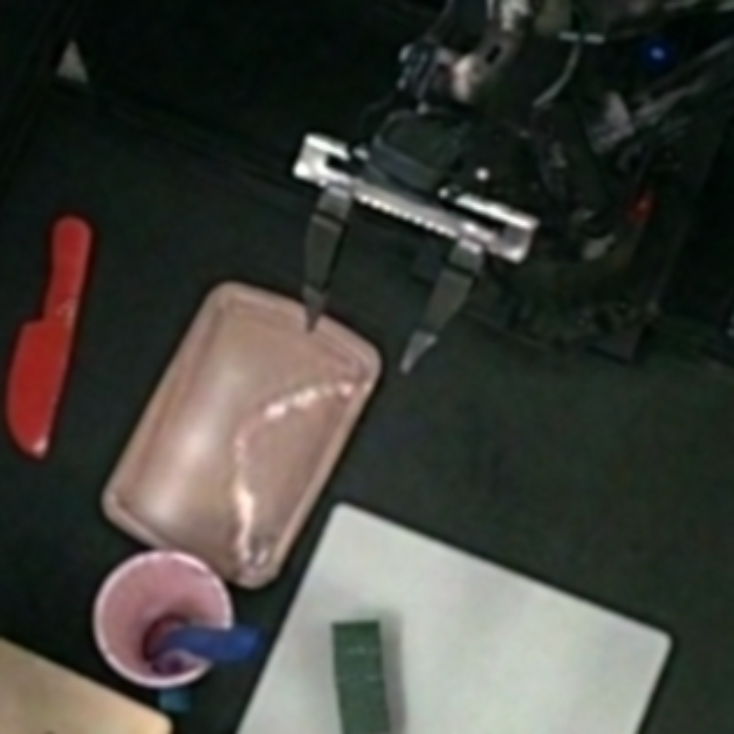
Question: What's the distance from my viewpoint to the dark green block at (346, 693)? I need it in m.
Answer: Roughly 1.9 metres

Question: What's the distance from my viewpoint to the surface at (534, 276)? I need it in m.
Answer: Roughly 2.0 metres

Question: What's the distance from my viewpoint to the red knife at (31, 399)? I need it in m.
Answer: Roughly 2.1 metres

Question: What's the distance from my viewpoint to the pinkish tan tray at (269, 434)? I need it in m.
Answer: Roughly 2.0 metres

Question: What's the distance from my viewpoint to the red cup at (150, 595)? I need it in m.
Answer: Roughly 2.0 metres

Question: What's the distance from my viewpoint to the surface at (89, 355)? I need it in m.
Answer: Roughly 2.1 metres

